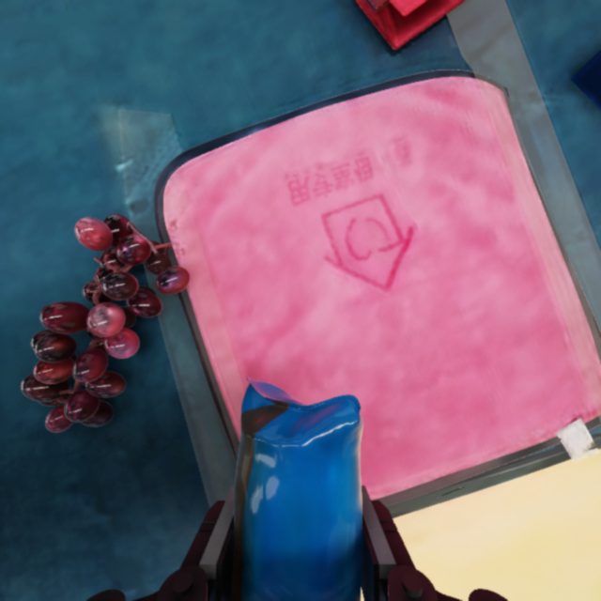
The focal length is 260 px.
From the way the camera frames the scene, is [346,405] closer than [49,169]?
Yes

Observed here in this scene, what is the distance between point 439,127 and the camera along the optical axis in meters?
0.20

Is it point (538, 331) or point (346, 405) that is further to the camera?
point (538, 331)

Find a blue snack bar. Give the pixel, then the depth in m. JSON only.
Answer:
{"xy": [321, 494], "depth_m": 0.078}

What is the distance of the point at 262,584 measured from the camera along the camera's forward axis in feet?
0.25

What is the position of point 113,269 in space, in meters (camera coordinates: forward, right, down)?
(0.170, -0.124, -0.020)

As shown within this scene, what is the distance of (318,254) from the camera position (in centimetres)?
19.4

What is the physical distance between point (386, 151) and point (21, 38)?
309 millimetres

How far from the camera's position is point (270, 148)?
7.67 inches

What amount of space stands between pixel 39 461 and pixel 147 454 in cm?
8.1

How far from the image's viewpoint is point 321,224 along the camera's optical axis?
0.639ft

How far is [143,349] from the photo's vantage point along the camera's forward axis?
0.647 ft

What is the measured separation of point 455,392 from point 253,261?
0.589 ft

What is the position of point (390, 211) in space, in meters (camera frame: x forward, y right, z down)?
(0.196, 0.069, -0.068)

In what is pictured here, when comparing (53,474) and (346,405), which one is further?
(53,474)

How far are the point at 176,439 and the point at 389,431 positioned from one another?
0.16 m

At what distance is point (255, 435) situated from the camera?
0.280 ft

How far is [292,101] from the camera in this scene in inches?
8.13
